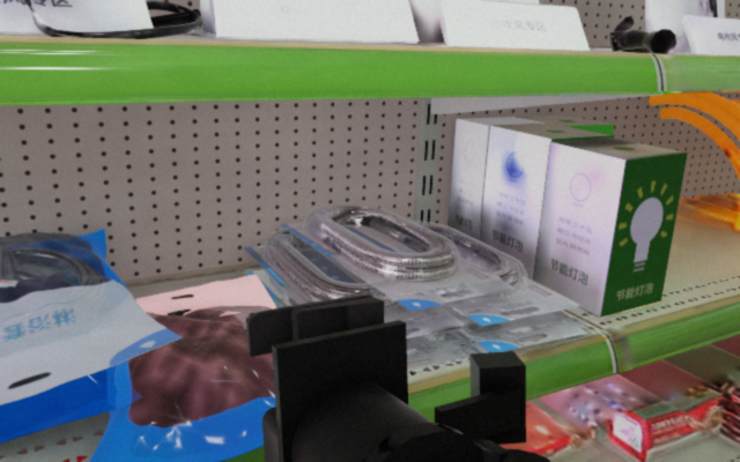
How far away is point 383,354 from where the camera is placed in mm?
305

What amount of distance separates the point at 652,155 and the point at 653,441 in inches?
20.84

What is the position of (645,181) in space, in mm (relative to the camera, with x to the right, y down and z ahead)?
(292, -52, 687)

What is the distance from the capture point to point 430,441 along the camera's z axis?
0.794ft

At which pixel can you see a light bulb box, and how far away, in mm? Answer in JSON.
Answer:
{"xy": [613, 220], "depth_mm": 684}

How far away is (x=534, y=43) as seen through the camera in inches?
24.14

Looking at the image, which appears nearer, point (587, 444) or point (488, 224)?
point (488, 224)

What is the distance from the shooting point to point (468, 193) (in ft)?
2.97

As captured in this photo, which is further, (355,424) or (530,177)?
(530,177)

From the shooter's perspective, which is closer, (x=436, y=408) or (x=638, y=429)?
(x=436, y=408)

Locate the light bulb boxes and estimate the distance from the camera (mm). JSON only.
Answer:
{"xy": [511, 184], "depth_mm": 824}

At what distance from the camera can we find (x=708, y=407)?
43.18 inches

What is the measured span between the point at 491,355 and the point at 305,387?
0.11 meters

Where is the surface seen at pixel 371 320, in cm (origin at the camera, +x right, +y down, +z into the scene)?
(0.1, 4.4, 31.9)

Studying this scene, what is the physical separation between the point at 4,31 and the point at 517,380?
14.35 inches

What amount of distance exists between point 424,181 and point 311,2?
44.2 centimetres

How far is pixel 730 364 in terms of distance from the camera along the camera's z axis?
1229 mm

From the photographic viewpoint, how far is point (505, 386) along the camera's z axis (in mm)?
333

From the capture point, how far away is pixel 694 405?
111.2cm
